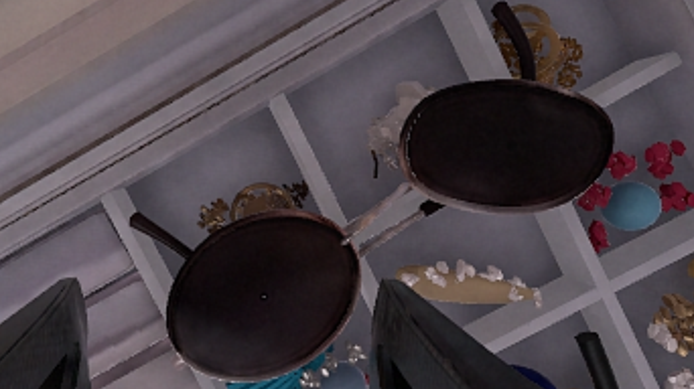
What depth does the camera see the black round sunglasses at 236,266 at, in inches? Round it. It's roughly 5in from the lens.
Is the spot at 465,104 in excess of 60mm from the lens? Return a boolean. True
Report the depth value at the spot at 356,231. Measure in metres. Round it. Close to 0.12m.
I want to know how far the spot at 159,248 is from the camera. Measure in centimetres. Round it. 15cm from the camera.
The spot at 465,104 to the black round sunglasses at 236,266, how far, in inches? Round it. That's roughly 3in.
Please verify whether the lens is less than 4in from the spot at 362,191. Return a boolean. False
